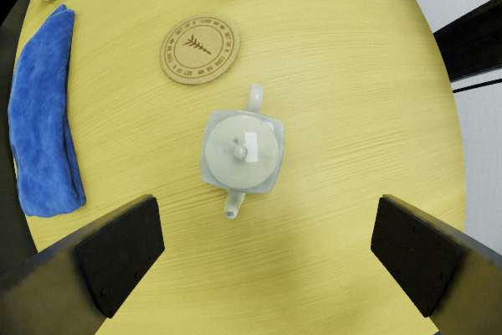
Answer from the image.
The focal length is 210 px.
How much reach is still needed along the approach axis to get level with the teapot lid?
79 millimetres.
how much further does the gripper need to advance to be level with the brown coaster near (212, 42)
157 millimetres.
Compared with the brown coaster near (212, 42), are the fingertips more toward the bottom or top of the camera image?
Bottom.
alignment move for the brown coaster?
62 millimetres left and 144 millimetres up.
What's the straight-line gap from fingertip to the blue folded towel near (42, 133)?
357 millimetres.
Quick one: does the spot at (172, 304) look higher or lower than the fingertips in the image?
Lower.
